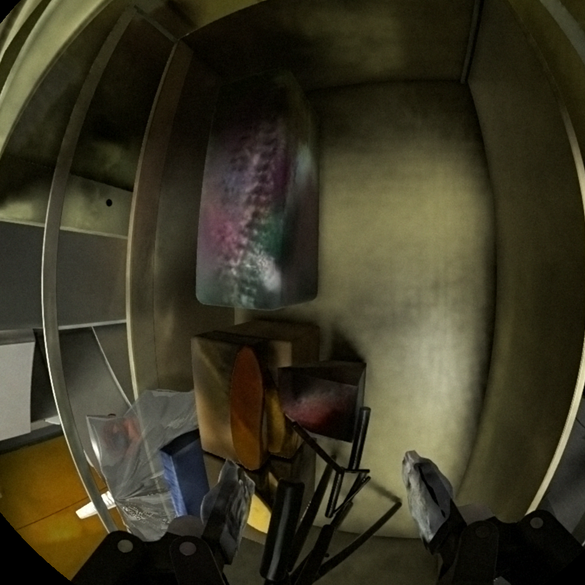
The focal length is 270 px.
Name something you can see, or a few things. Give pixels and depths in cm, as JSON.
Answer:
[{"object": "dark angular container", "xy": [331, 412], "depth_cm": 20.5}, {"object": "small black tripod", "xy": [282, 550], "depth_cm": 11.2}, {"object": "dark patterned case", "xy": [241, 180], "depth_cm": 20.6}]

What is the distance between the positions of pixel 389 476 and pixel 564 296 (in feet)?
0.963

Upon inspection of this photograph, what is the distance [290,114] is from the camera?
0.661ft

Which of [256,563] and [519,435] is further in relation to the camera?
[256,563]

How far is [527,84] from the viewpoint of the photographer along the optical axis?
0.097 m

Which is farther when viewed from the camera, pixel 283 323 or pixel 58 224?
pixel 283 323

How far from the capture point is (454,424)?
249 mm

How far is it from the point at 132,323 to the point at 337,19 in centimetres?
34.2

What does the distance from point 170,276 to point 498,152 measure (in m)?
0.345

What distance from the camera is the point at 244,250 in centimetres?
20.7

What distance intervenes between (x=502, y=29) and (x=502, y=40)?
1.1cm

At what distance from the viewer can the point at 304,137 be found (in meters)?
0.237

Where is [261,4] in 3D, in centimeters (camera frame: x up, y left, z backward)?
(26.4, 3.5, -14.8)

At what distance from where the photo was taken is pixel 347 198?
28.5 centimetres

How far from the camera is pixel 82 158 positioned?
16.2 centimetres

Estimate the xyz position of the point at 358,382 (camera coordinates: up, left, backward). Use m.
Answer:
(-0.082, -0.058, -0.230)

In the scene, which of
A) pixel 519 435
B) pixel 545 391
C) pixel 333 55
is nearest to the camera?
pixel 545 391

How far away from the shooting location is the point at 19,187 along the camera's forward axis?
10.9cm
